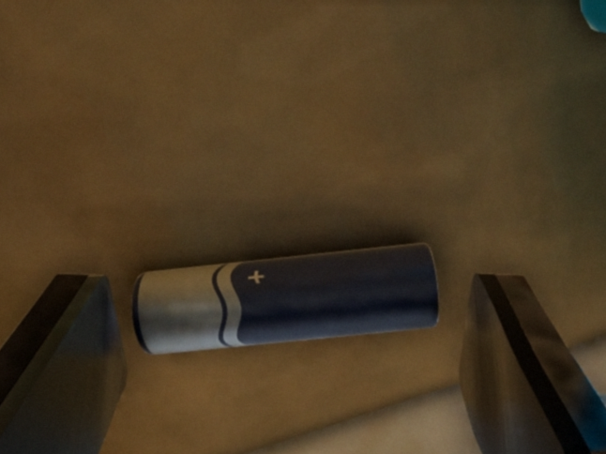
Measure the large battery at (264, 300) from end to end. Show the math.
True span ≈ 4.8 cm
Edges: (131, 314), (437, 284)
Apparent span = √((437 − 131)² + (314 − 284)²) = 307 px
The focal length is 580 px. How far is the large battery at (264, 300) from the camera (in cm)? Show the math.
Depth = focal length × true span / apparent span = 580 × 4.8 / 307 = 9.1 cm
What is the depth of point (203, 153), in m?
0.09
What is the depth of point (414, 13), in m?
0.07
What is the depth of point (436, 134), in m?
0.09
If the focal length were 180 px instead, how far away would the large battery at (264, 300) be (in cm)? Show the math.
Depth = focal length × true span / apparent span = 180 × 4.8 / 307 = 2.8 cm
